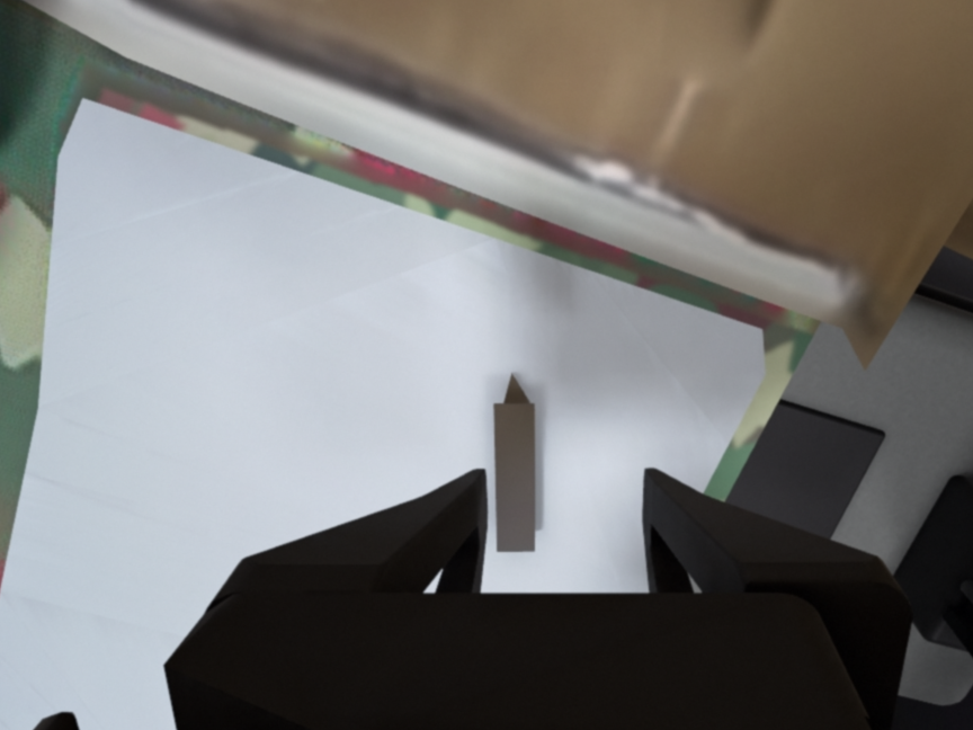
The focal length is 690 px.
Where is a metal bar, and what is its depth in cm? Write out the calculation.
Pixel: (514, 468)
Opposite edges: (514, 376), (514, 551)
Size in the image = 551 - 376 = 175 px
Real size ≈ 5.7 cm
Distance from the camera = focal length × real size / size in the image = 690 × 5.7 / 175 = 22.5 cm
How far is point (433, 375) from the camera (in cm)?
20.8
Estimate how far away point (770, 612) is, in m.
0.075
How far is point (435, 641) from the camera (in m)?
0.073
